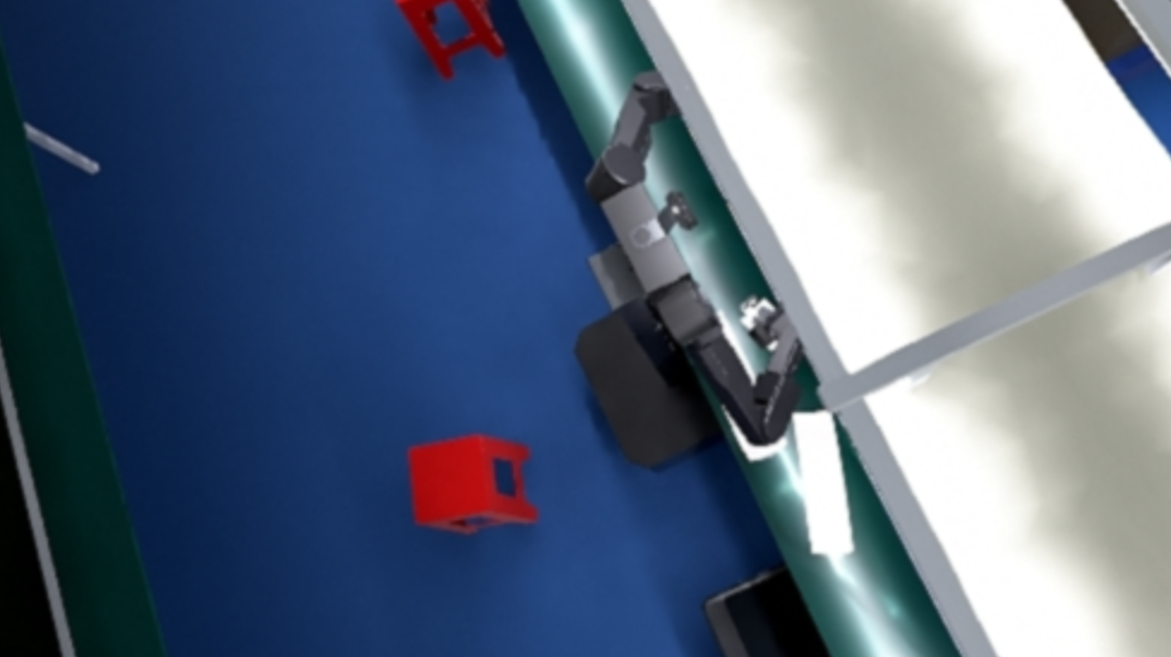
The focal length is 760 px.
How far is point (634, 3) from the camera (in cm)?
139.2
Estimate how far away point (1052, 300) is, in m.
1.133
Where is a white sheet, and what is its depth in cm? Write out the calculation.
Location: (814, 468)
Endpoints: (813, 412), (833, 553)
Size in pixels = √((833 − 813)² + (553 − 412)²) = 142 px
Physical size ≈ 40.3 cm
Distance = focal length × physical size ÷ size in pixels = 760 × 40.3 ÷ 142 = 215.7 cm
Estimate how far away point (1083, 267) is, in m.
1.133
